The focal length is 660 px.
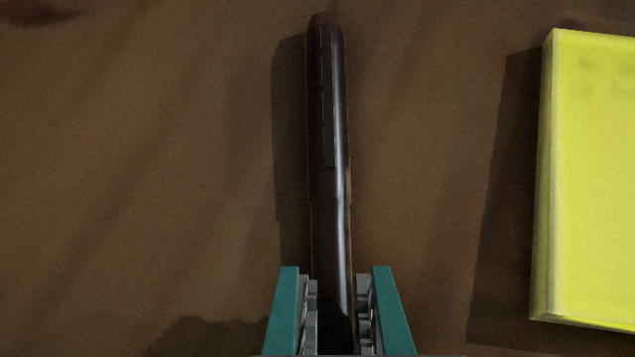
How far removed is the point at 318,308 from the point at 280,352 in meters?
0.04

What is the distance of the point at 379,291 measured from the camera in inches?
5.24

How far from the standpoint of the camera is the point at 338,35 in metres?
0.17

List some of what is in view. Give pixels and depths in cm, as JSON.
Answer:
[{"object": "dark pen", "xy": [321, 96], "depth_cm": 16.6}]

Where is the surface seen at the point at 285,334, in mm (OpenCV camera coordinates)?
(-6, 28, 120)

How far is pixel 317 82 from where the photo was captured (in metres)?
0.17

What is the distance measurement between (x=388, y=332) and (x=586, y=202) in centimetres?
6.6

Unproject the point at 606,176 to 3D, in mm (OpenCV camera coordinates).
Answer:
(69, -1, 159)

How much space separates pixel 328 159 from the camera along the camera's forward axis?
0.16 m

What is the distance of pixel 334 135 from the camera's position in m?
0.16

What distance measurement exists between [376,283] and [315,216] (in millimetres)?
29

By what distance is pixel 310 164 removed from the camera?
0.16 m

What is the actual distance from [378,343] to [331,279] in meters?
0.04

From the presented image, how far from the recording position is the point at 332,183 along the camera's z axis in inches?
6.28

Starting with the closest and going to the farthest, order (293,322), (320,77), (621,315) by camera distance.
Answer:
(293,322)
(621,315)
(320,77)

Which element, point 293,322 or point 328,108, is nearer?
point 293,322

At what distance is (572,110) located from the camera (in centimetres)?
16.5

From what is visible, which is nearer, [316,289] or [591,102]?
[316,289]
